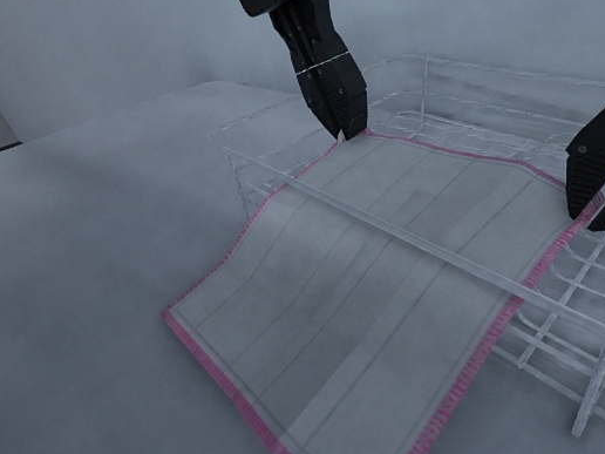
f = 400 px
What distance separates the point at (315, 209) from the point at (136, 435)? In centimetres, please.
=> 18.3 centimetres
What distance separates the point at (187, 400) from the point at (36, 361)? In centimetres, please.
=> 13.1 centimetres
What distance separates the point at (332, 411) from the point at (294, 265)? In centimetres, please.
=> 12.0 centimetres
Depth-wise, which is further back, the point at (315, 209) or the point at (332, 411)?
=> The point at (315, 209)
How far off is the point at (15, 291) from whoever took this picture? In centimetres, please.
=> 41.8 centimetres
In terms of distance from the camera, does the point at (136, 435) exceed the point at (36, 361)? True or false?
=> False
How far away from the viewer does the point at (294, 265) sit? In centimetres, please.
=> 30.2 centimetres
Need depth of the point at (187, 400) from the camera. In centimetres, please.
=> 28.5 centimetres
